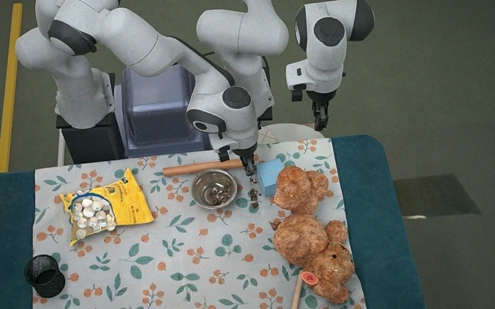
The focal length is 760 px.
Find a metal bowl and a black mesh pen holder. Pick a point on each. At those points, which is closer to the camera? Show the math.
Metal bowl: at (202, 189), depth: about 220.8 cm
Black mesh pen holder: at (51, 280), depth: about 196.6 cm
Compare the depths: 196.6 < 220.8
Closer: black mesh pen holder
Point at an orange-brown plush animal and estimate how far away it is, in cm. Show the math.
Position in the image: (320, 245)
Edges: (294, 165), (323, 297)
Span in the image = sqrt((323 - 294)^2 + (297 - 165)^2) = 135 px
Physical span: about 35.4 cm
Distance from the camera = focal length * physical span / span in the image = 760 * 35.4 / 135 = 199.3 cm
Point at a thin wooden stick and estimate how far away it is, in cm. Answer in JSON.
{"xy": [299, 279], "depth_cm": 204.3}
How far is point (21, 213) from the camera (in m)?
2.19
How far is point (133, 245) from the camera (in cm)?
211.9
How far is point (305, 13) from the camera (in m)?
1.73
